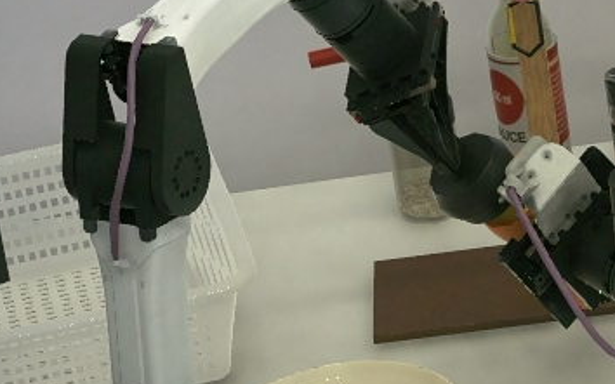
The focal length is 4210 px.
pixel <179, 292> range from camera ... 313 centimeters
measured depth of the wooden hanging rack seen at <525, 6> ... 358 centimeters
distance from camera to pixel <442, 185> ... 338 centimeters
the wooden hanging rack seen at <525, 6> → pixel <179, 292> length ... 58 centimeters
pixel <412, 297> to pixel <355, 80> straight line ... 36 centimeters
